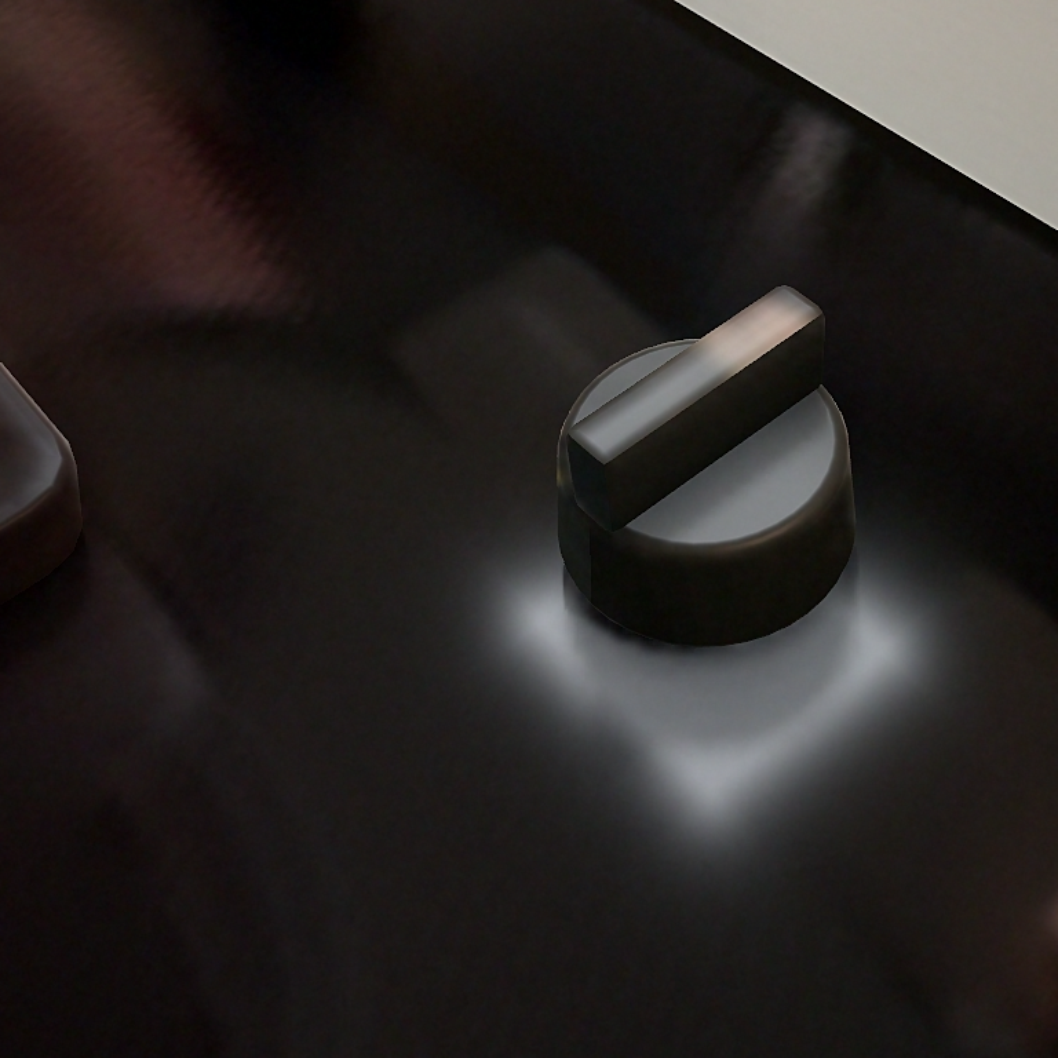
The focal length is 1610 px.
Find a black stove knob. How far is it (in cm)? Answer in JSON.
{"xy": [751, 462], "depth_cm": 21.6}
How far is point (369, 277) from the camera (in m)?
0.283
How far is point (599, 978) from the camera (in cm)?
20.0
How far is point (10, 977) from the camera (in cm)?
20.9
